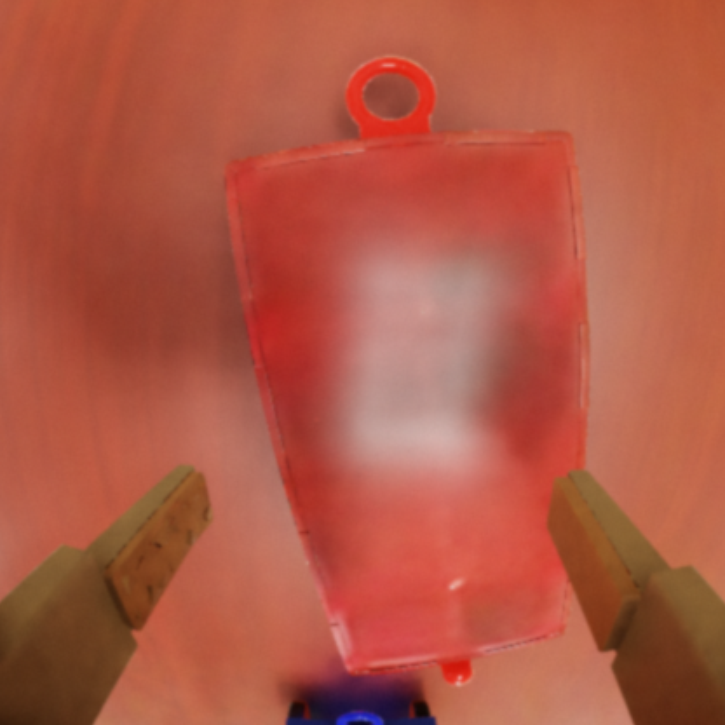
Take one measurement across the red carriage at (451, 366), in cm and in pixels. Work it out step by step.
True size ≈ 7.4 cm
Endpoints: (259, 391), (590, 349)
Apparent size = √((590 − 259)² + (391 − 349)²) = 334 px
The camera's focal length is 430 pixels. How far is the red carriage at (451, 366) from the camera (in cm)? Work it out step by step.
Depth = focal length × true size / apparent size = 430 × 7.4 / 334 = 9.5 cm
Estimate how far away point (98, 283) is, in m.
0.114
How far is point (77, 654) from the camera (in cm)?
3.7
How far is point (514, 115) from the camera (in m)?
0.116
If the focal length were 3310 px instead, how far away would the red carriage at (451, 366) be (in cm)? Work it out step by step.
Depth = focal length × true size / apparent size = 3310 × 7.4 / 334 = 73.3 cm
